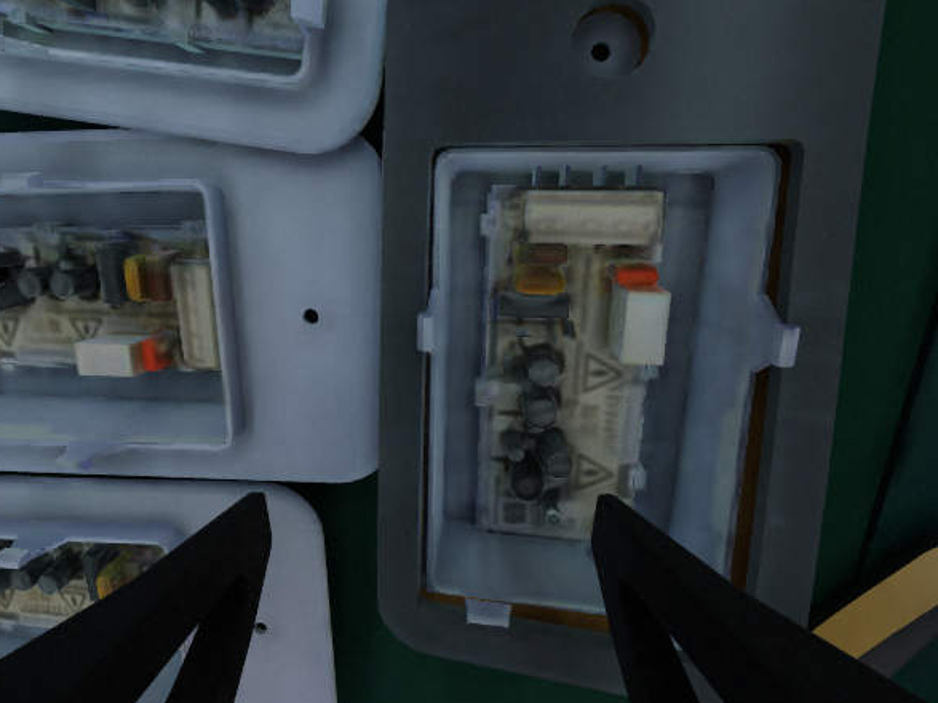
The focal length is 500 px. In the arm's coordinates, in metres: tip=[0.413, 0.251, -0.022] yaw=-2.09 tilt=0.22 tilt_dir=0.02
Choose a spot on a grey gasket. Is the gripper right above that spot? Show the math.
Grey gasket: at (790, 72)
Where the gripper would land: (450, 406)
Gap right in the picture ≈ 0.069 m
Gap up in the picture ≈ 0.088 m
Picture right, in the arm's axes = (cos(yaw), sin(yaw)) = (cos(-2.09), sin(-2.09)) = (-0.496, -0.868)
Picture up, in the arm's axes = (-sin(yaw), cos(yaw)) = (0.868, -0.496)
Move = gap right × picture right + gap up × picture up = 0.069 × (-0.496, -0.868) + 0.088 × (0.868, -0.496) = (0.042, -0.104) m
Target = tip + move = (0.413, 0.251) + (0.042, -0.104) = (0.455, 0.147) m
Distance to move = √(0.042² + (-0.104)²) = 0.112 m
Lined up (within 0.02 m)? 0.112 ≥ 0.02, so no
